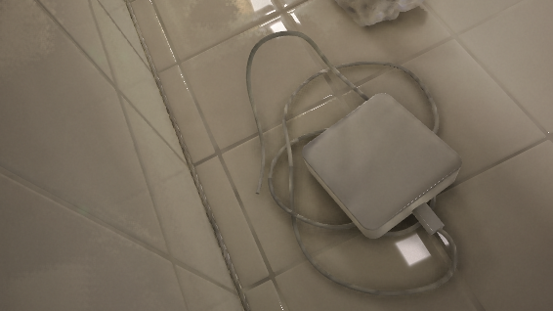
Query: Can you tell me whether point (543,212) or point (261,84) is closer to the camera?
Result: point (543,212)
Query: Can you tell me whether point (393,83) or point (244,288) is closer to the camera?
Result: point (244,288)
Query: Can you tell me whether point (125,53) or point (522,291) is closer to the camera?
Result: point (522,291)
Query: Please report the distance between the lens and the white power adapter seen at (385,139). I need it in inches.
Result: about 11.2 in
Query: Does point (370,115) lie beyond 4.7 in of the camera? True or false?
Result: true
